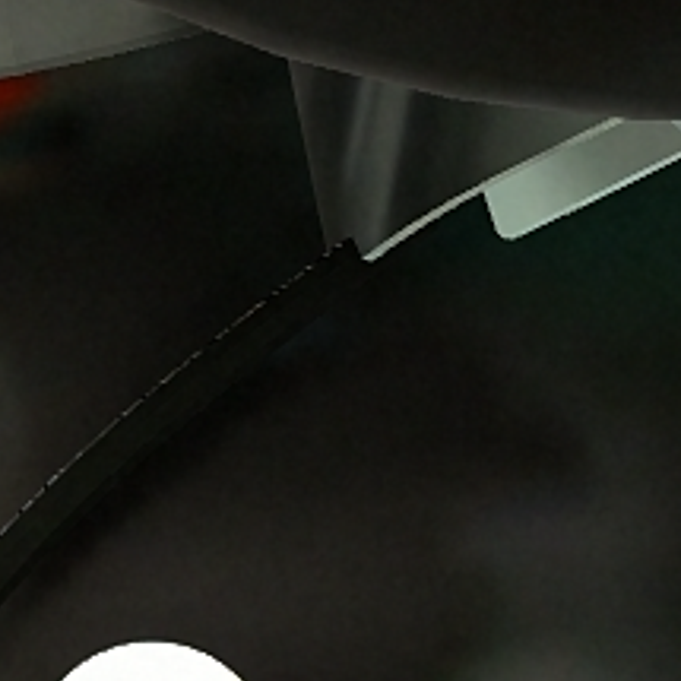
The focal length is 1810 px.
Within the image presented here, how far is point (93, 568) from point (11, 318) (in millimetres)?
25

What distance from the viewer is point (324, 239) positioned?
0.568 ft

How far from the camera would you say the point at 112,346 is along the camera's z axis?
0.551 ft

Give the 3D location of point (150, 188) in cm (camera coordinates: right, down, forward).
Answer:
(-1.8, -1.4, 17.3)

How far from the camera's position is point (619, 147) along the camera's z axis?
165 mm

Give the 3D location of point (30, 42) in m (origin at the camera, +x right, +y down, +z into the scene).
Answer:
(-0.017, -0.017, 0.101)

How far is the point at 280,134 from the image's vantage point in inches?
6.93

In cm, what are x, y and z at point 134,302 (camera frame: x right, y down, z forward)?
(-1.9, -0.4, 16.9)

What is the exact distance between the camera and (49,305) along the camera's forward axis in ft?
0.553

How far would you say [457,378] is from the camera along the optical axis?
17.0 cm

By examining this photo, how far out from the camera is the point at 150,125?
175 mm

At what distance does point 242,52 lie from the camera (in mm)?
178

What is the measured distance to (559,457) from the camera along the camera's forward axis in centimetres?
16.9
